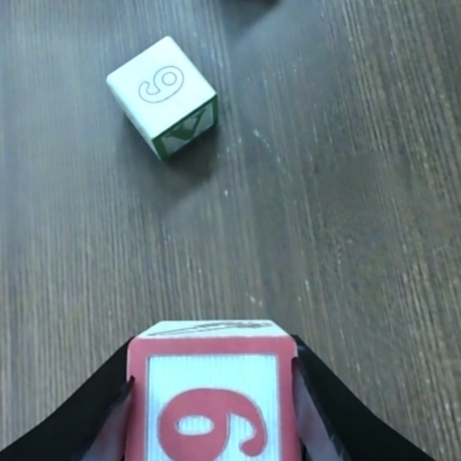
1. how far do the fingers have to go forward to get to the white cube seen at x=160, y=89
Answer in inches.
3.4
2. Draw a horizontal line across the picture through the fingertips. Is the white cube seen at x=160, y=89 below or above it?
Above
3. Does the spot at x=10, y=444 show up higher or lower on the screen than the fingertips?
Lower
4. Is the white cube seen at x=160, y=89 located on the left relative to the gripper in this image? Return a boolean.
True
